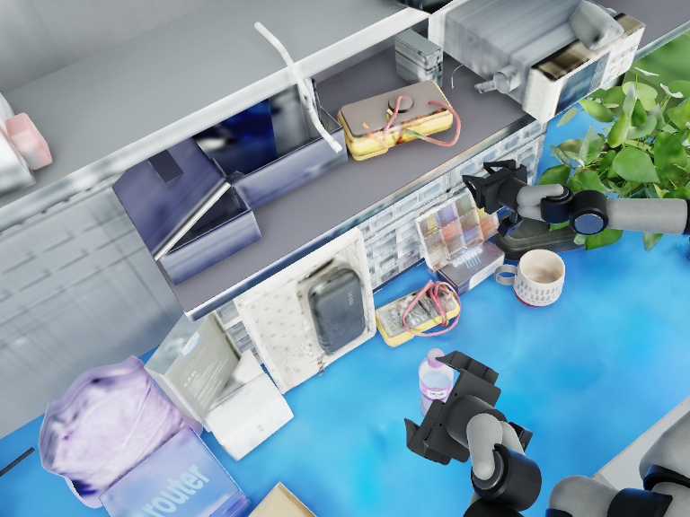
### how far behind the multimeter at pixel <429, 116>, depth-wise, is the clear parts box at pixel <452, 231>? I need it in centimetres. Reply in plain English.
Behind the multimeter at pixel <429, 116>, at a greater camera distance, sits the clear parts box at pixel <452, 231>, by 33.2 cm.

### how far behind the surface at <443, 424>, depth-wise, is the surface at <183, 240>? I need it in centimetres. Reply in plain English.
Behind the surface at <443, 424>, at a greater camera distance, sits the surface at <183, 240>, by 19.3 cm.

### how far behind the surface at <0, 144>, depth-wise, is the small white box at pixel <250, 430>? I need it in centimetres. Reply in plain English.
Behind the surface at <0, 144>, at a greater camera distance, sits the small white box at pixel <250, 430>, by 46.5 cm.

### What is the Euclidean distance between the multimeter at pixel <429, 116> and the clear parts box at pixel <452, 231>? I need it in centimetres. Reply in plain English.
The segment joining the multimeter at pixel <429, 116> and the clear parts box at pixel <452, 231> has a length of 38.4 cm.

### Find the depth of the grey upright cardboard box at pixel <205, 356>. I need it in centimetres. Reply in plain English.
The depth at the grey upright cardboard box at pixel <205, 356> is 104.2 cm.

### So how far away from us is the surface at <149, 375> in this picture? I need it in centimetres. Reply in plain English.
The z-distance from the camera to the surface at <149, 375> is 102.2 cm.

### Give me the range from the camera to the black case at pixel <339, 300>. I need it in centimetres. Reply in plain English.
The camera is separated from the black case at pixel <339, 300> by 109.9 cm.

